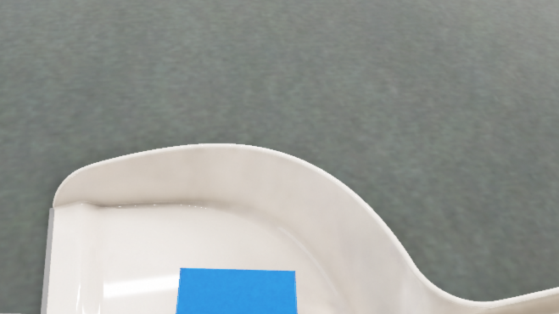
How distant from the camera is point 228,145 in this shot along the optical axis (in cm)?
18.8

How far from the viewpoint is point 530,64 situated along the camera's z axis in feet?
1.116

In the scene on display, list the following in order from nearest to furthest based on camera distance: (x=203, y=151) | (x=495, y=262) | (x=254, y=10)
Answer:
(x=203, y=151) < (x=495, y=262) < (x=254, y=10)

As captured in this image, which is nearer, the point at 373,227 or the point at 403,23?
the point at 373,227

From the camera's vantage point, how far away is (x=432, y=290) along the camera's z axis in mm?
149

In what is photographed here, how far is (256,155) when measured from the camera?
18.9 centimetres

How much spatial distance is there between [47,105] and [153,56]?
82mm

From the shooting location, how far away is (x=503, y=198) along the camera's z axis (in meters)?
0.260

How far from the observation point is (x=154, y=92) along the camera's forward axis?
26.6cm

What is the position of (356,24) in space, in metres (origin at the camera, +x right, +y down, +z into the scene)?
(0.063, -0.110, 0.339)

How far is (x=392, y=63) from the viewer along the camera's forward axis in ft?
1.043

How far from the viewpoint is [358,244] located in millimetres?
179

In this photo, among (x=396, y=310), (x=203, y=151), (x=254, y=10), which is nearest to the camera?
(x=396, y=310)

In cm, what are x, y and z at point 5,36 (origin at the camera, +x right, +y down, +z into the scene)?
(-20.3, -8.9, 27.5)

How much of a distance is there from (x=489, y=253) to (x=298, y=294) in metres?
0.118

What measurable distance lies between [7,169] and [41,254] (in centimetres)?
6.1

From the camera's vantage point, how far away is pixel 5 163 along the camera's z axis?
219 millimetres

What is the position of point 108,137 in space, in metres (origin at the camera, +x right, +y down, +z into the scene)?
(-0.110, -0.013, 0.240)

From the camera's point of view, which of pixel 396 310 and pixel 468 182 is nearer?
pixel 396 310

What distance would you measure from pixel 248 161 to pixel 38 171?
0.131m

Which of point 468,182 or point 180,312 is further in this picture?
point 468,182

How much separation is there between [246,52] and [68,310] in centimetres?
21.2

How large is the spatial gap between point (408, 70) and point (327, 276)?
0.184 meters
